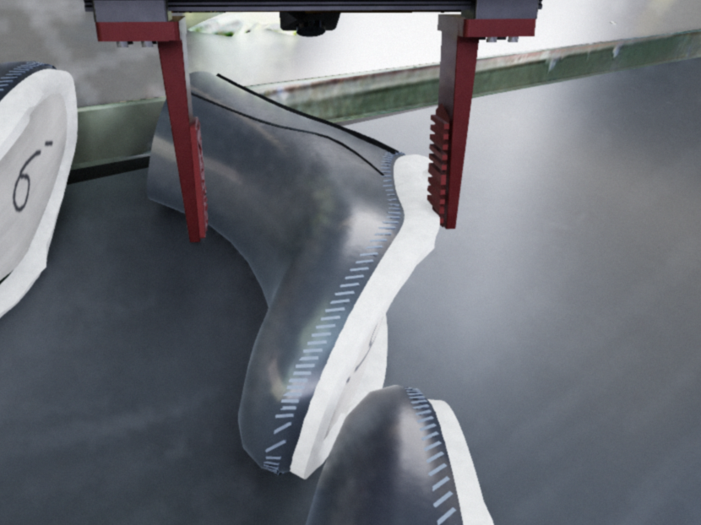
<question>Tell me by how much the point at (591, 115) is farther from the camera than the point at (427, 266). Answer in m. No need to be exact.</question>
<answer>approximately 0.25 metres</answer>
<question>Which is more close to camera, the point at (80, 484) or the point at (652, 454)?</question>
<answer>the point at (80, 484)</answer>
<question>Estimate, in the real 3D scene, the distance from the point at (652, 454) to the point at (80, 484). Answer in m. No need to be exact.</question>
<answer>approximately 0.24 metres</answer>
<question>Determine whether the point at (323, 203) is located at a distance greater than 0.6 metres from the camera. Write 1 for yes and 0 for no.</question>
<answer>0</answer>
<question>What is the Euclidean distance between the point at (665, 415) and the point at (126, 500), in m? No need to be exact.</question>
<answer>approximately 0.24 metres</answer>
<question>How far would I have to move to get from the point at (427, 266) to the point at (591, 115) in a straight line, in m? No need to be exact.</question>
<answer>approximately 0.34 metres</answer>
